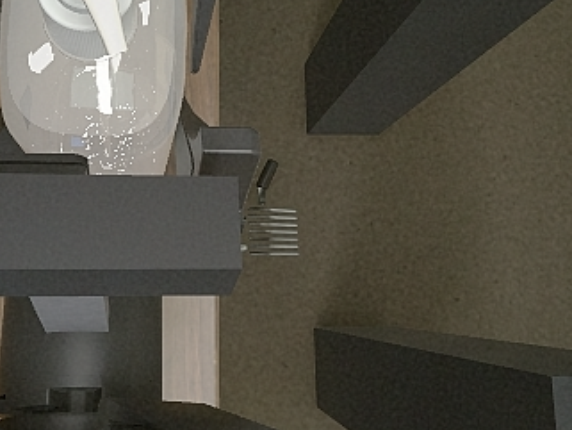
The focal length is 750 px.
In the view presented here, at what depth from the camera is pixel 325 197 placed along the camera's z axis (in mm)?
1434

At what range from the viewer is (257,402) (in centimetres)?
137.4

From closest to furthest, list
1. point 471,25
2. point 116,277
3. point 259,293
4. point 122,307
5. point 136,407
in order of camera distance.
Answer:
point 116,277
point 136,407
point 122,307
point 471,25
point 259,293

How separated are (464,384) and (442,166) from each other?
2.693 feet

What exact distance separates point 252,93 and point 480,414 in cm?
89.1

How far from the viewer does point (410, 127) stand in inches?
58.10

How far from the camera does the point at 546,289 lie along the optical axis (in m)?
1.481

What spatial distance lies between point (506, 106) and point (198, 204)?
141.2 centimetres

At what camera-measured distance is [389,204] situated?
1452 mm

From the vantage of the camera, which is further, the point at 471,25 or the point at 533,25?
the point at 533,25

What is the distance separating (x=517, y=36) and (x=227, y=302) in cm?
78.5

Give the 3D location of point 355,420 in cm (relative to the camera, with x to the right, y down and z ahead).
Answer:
(9.7, 29.1, 110.7)

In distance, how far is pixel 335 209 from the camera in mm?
1435

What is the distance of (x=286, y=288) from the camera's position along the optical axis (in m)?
1.404

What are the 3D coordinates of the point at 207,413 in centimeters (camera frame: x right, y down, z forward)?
(-2.3, 5.6, 21.7)

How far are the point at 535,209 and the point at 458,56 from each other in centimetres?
60.2

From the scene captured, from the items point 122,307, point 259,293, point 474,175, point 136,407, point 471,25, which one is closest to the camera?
point 136,407

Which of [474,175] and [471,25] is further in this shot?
[474,175]

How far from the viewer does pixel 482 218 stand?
1.478 meters

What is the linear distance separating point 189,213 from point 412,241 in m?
1.289

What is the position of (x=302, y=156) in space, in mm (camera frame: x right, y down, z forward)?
(29, -113, 1436)

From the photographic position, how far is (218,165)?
260 millimetres
